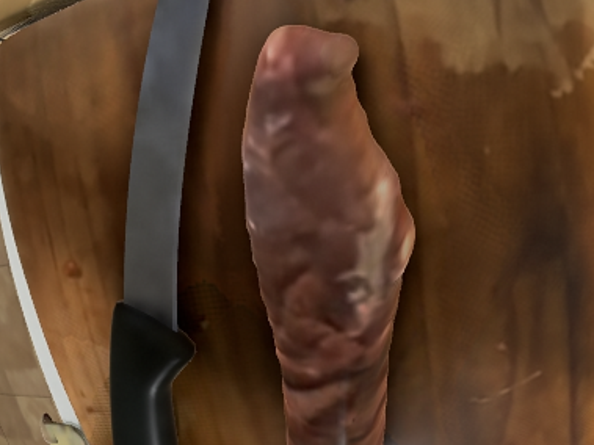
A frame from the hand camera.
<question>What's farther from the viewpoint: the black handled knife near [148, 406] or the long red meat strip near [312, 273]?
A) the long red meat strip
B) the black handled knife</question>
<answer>B) the black handled knife</answer>
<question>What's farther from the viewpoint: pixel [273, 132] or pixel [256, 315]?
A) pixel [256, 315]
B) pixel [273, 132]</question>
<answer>A) pixel [256, 315]</answer>
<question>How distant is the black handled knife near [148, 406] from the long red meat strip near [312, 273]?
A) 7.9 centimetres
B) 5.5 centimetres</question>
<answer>A) 7.9 centimetres</answer>
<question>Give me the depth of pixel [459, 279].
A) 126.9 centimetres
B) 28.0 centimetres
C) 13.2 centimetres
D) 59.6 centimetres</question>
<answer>C) 13.2 centimetres</answer>
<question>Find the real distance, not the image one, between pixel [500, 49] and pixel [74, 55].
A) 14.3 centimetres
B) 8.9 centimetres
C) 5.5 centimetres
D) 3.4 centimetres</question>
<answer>A) 14.3 centimetres</answer>
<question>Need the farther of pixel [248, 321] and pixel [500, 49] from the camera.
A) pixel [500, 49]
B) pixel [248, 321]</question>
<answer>B) pixel [248, 321]</answer>
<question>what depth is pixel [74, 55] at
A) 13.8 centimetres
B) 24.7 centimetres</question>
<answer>A) 13.8 centimetres</answer>
